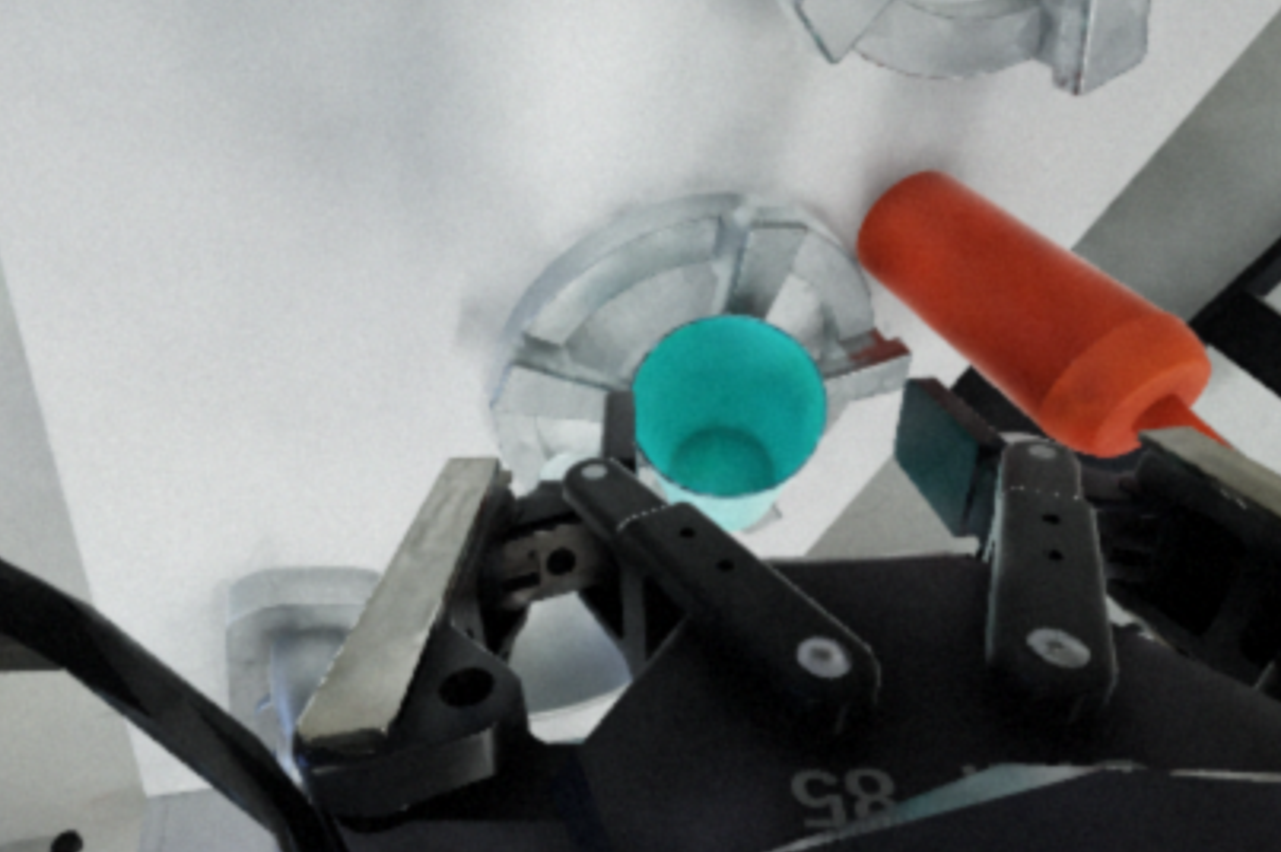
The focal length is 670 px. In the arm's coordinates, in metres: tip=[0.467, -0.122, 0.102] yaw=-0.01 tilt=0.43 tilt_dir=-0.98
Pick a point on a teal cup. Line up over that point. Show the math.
Teal cup: at (739, 443)
Going straight down, the gripper lands at: (726, 350)
Offset right in the picture ≈ 0.010 m
Offset up in the picture ≈ -0.050 m
Picture right, in the arm's axes = (cos(yaw), sin(yaw)) = (cos(-0.01), sin(-0.01)) = (1.000, -0.010)
Picture up, in the arm's axes = (-sin(yaw), cos(yaw)) = (0.010, 1.000)
Move = offset right × picture right + offset up × picture up = 0.010 × (1.000, -0.010) + (-0.050) × (0.010, 1.000) = (0.009, -0.050) m
New position = tip + move = (0.467, -0.122) + (0.009, -0.050) = (0.476, -0.172) m
Length of the move = √(0.009² + (-0.050)²) = 0.051 m
Lined up before moving (within 0.02 m)? 0.051 ≥ 0.02, so no
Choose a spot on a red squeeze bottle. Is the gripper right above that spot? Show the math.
Red squeeze bottle: at (983, 274)
Going straight down, the gripper lands at: (726, 350)
Offset right in the picture ≈ 0.061 m
Offset up in the picture ≈ 0.021 m
Picture right, in the arm's axes = (cos(yaw), sin(yaw)) = (cos(-0.01), sin(-0.01)) = (1.000, -0.010)
Picture up, in the arm's axes = (-sin(yaw), cos(yaw)) = (0.010, 1.000)
Move = offset right × picture right + offset up × picture up = 0.061 × (1.000, -0.010) + 0.021 × (0.010, 1.000) = (0.061, 0.020) m
New position = tip + move = (0.467, -0.122) + (0.061, 0.020) = (0.528, -0.102) m
Length of the move = √(0.061² + 0.020²) = 0.064 m
Lined up (within 0.02 m)? 0.064 ≥ 0.02, so no
